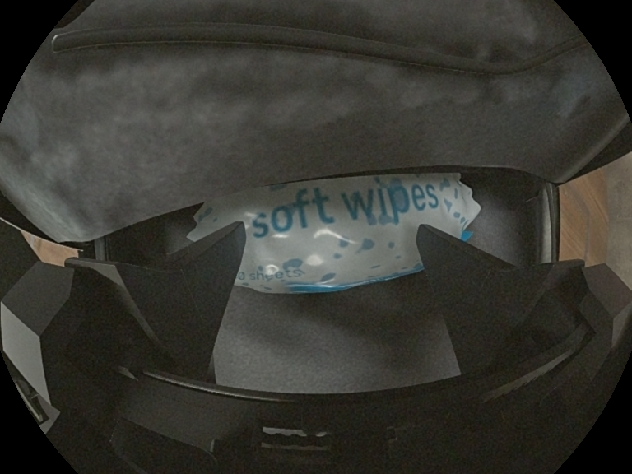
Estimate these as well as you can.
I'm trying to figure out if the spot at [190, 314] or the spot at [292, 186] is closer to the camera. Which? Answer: It's the spot at [190, 314].
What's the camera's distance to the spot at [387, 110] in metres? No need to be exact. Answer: 0.05 m or so.
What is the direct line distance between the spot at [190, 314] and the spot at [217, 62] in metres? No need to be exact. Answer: Just about 0.07 m.
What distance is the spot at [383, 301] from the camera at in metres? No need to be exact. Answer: Around 0.16 m.
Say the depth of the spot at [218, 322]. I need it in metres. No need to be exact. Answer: It's roughly 0.08 m from the lens.
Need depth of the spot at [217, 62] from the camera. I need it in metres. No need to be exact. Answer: The camera is 0.03 m from the spot at [217, 62].
